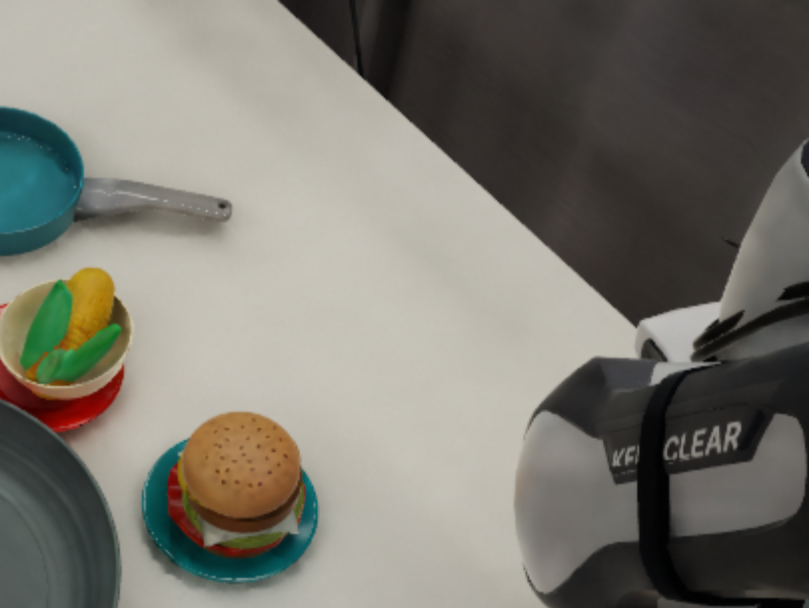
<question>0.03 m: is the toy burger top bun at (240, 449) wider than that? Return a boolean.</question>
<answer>True</answer>
